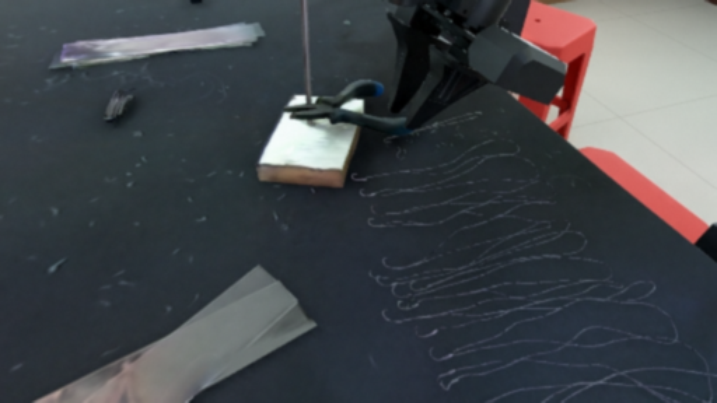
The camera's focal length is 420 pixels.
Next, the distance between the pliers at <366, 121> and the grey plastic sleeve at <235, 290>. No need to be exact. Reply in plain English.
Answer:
The vector from the pliers at <366, 121> to the grey plastic sleeve at <235, 290> has a length of 17 cm.
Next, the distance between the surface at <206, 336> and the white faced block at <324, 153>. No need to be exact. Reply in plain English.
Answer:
The vector from the surface at <206, 336> to the white faced block at <324, 153> has a length of 16 cm.
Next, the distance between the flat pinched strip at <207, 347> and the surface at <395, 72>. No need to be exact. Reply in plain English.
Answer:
The vector from the flat pinched strip at <207, 347> to the surface at <395, 72> has a length of 25 cm.
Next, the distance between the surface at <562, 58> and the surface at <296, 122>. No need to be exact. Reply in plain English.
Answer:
The vector from the surface at <562, 58> to the surface at <296, 122> has a length of 110 cm.
